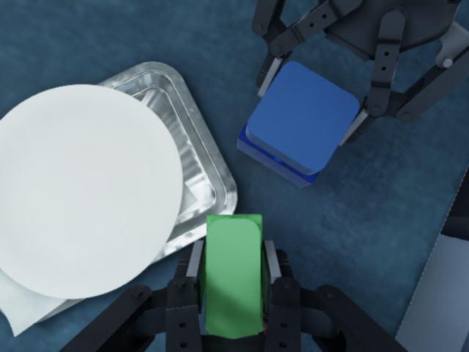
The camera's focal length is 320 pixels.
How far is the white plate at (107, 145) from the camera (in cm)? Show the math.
Real span ≈ 20.7 cm
Edges: (91, 85), (91, 297)
Span in the image = 297 − 85 = 212 px
Distance from the camera = focal length × real span / span in the image = 320 × 20.7 / 212 = 31.2 cm
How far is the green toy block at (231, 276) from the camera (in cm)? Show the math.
Real span ≈ 2.8 cm
Edges: (206, 276), (262, 276)
Span in the image = 262 − 206 = 56 px
Distance from the camera = focal length × real span / span in the image = 320 × 2.8 / 56 = 16.0 cm
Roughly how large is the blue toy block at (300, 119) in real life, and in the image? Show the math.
Real span ≈ 7.8 cm
Edges: (270, 168), (326, 79)
Span in the image = √((326 − 270)² + (168 − 79)²) = 105 px
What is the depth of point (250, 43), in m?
0.355
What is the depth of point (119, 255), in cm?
31.7
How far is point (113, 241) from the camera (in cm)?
32.2
